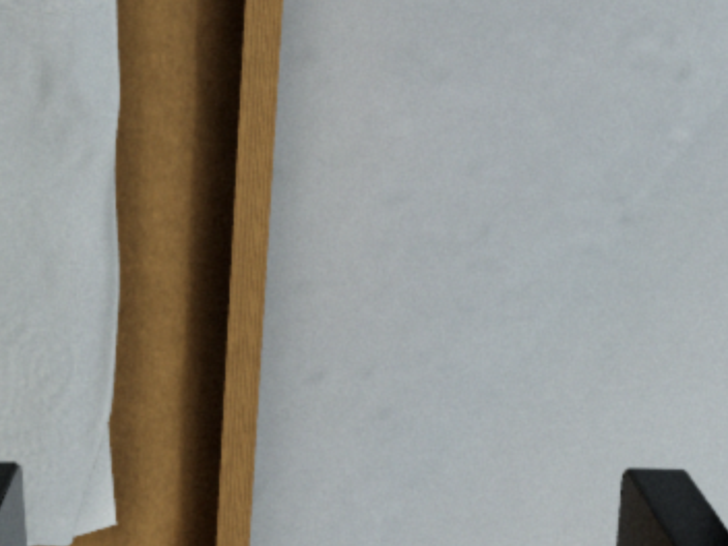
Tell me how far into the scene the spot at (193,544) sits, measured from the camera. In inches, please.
14

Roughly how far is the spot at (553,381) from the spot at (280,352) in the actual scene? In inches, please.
3

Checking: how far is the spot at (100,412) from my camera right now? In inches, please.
13

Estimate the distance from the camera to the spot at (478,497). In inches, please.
14

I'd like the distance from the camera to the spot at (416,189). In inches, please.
13

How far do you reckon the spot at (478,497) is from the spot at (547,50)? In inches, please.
5

